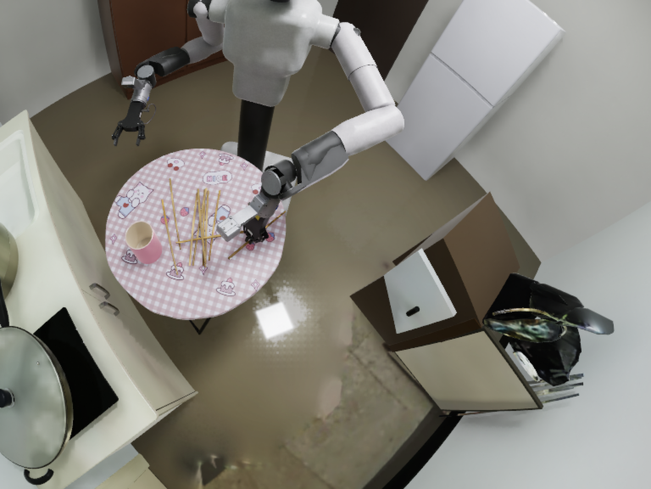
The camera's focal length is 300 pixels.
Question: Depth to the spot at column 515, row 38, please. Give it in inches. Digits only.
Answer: 45.3

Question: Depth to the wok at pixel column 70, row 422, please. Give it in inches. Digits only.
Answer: 15.5

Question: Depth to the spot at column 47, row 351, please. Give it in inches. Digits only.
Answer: 16.5

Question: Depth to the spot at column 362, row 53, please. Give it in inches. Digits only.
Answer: 27.2

